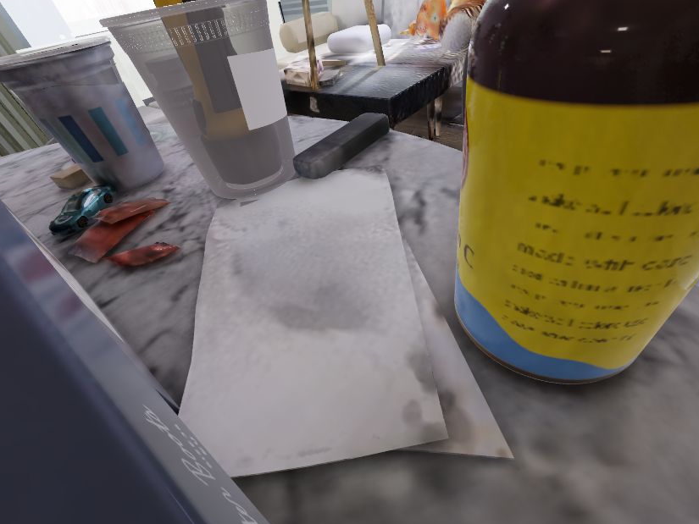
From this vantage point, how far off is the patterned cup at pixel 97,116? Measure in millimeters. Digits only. 304
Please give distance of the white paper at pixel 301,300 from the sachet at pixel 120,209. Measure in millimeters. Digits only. 218
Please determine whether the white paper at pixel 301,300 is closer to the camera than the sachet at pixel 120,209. yes
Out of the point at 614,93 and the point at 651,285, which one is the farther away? point at 651,285
